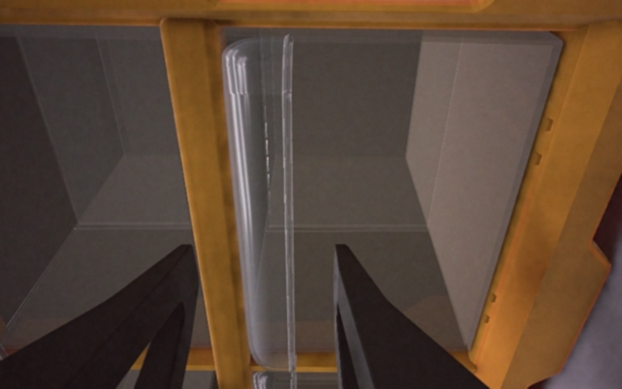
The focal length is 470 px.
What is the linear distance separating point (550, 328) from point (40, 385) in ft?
0.457

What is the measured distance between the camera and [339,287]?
0.103m

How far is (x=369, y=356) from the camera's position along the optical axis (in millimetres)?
70

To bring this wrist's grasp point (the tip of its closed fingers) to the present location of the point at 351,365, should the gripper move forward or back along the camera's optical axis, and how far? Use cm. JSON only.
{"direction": "back", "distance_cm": 1.8}

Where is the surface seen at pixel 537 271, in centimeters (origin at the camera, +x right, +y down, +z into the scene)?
(6.5, 2.2, 13.6)

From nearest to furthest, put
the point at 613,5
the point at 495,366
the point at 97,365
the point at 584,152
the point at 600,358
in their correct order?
the point at 97,365
the point at 613,5
the point at 584,152
the point at 600,358
the point at 495,366

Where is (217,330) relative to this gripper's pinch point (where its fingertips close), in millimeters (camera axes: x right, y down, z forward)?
(-19, 27, 33)

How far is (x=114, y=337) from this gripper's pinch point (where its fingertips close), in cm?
5.2

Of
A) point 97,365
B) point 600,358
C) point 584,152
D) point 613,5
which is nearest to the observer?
point 97,365

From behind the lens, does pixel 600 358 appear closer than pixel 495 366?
Yes

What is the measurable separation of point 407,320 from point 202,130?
6.7cm

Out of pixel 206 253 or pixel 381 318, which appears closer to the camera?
pixel 381 318

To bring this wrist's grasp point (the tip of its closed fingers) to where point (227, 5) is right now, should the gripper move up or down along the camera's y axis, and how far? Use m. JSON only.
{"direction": "up", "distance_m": 0.056}

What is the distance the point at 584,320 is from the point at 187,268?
119mm

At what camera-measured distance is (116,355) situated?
0.254ft

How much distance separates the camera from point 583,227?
12.5cm

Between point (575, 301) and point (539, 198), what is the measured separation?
1.43 inches

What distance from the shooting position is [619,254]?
131 mm

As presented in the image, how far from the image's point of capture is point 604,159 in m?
0.113

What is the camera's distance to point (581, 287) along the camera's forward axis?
0.137 metres

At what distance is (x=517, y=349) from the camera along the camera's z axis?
153mm

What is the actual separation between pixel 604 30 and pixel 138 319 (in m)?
0.112

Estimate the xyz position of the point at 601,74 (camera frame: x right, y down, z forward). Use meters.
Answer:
(0.065, -0.027, 0.106)

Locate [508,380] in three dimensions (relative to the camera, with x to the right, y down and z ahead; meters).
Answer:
(0.067, 0.063, 0.162)

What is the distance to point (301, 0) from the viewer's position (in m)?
0.095

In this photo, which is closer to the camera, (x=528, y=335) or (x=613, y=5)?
(x=613, y=5)
